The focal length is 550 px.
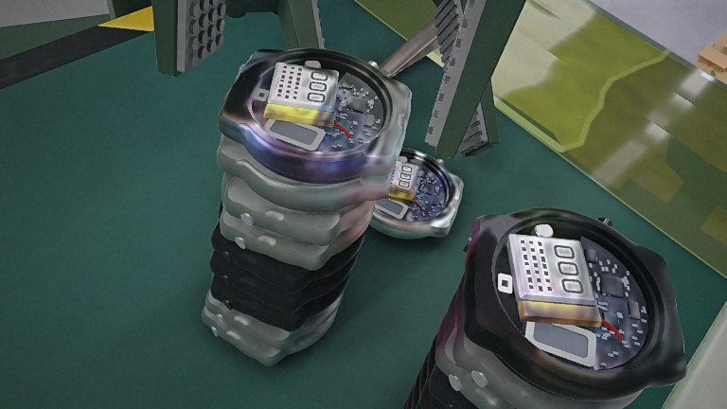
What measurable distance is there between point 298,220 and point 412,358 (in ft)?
0.264

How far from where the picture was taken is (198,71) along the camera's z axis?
0.270 metres

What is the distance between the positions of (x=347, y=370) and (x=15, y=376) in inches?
4.13

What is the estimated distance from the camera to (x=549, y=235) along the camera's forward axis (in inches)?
5.04

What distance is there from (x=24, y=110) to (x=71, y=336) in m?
0.113

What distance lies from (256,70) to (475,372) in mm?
92

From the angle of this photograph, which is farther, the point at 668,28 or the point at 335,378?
the point at 668,28

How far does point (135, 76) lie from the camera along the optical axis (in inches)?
10.31

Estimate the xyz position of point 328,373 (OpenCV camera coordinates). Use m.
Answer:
(-0.012, 0.057, 0.188)

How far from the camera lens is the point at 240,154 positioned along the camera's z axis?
140mm

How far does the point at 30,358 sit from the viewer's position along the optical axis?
17.7 centimetres

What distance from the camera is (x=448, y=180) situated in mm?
236

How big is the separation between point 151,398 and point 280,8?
0.155m

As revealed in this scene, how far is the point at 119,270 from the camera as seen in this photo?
0.200 meters

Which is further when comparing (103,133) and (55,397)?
(103,133)

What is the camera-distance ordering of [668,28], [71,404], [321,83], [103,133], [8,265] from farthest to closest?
[668,28]
[103,133]
[8,265]
[71,404]
[321,83]

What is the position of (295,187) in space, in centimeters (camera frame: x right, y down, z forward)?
(-1.7, -0.4, 13.6)

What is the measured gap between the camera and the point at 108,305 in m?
0.192

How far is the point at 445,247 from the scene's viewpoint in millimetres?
227

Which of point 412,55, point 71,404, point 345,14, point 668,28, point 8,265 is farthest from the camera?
point 668,28

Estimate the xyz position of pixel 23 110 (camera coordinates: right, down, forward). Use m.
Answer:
(-0.147, -0.041, 0.240)

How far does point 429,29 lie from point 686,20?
0.189 m

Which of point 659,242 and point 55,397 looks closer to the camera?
point 55,397
